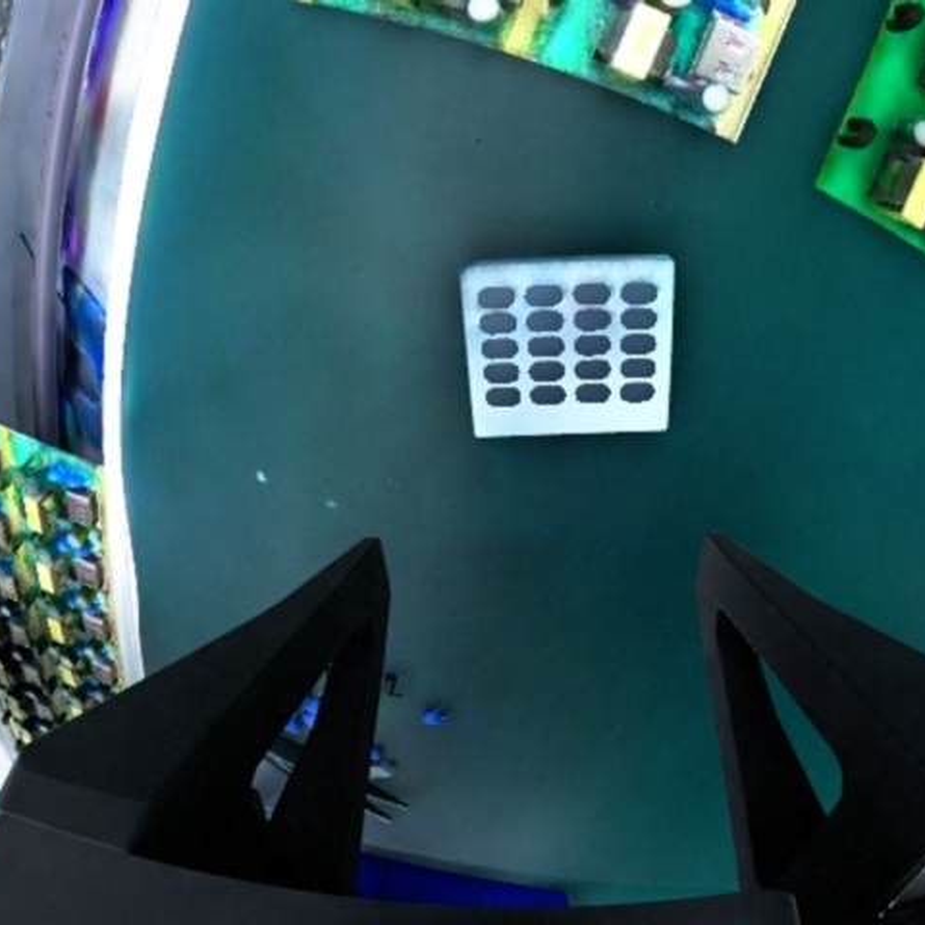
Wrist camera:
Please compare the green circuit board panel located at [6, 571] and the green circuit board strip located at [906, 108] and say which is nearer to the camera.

The green circuit board strip

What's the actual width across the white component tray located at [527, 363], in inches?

1.7 inches

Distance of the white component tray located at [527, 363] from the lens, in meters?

0.138 meters

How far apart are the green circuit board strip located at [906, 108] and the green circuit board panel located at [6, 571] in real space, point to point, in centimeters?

33.4 centimeters

